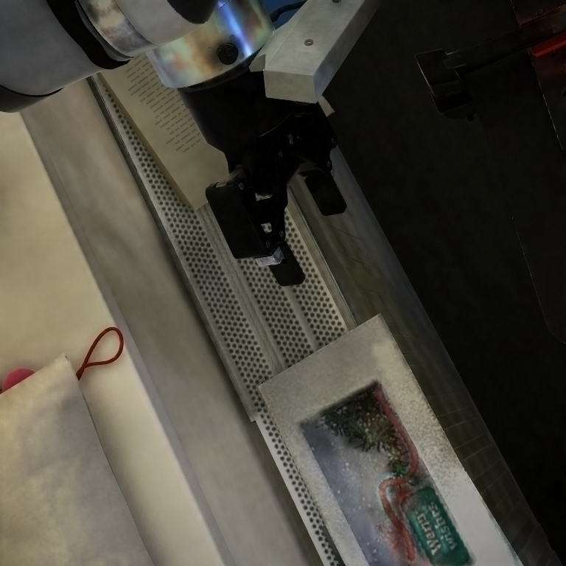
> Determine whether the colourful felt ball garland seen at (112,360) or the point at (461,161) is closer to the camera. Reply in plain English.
Pretty sure it's the colourful felt ball garland seen at (112,360).
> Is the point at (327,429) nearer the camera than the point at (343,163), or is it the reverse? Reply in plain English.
Looks like the point at (327,429).
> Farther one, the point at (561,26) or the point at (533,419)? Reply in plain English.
The point at (533,419) lies farther out.
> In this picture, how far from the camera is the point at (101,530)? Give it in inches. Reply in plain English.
It's about 27.6 in away.
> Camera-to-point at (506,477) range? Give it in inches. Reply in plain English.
Roughly 48.4 in from the viewpoint.
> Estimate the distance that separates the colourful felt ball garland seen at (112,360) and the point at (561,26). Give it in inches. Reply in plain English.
About 14.0 in, straight-line.
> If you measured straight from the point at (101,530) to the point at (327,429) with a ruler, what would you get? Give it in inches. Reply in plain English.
Best guess: 10.5 in.
